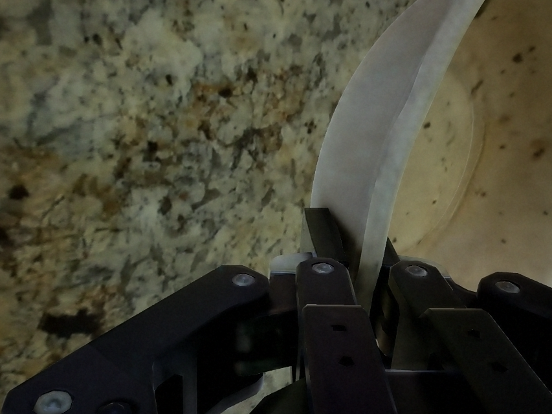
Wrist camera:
How far from the spot at (15, 295) is the spot at (134, 61) in cm? Use a full sentence.
A straight line from the spot at (134, 61) to the spot at (15, 295) would be 11.0cm long.
Would you say the spot at (401, 29) is behind the spot at (133, 134), depth-wise, from the camera's view?
no
More than 9.2cm between the camera and the spot at (15, 295)?
yes
